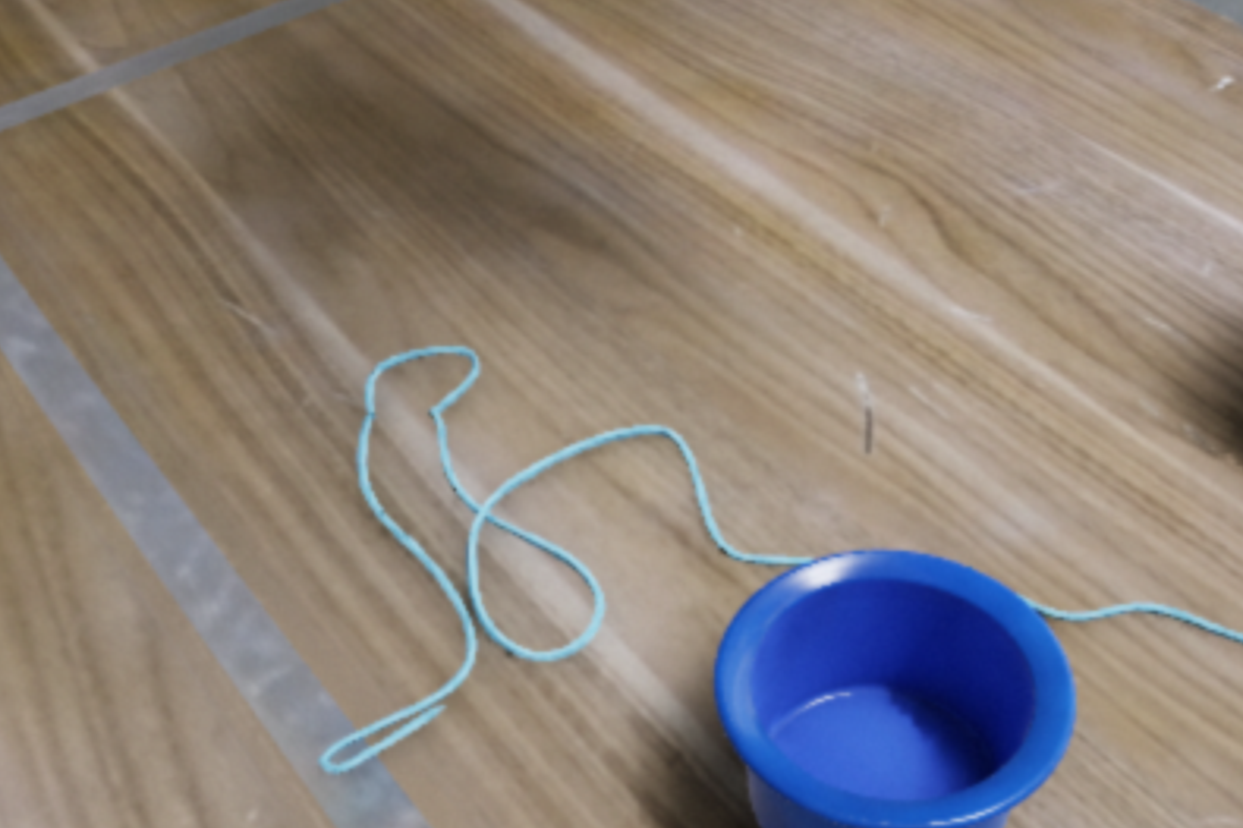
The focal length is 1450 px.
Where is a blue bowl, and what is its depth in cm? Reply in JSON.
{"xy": [917, 672], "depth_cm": 37.9}
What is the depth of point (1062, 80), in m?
0.578
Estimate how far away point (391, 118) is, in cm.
60.2
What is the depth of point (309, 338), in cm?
51.1
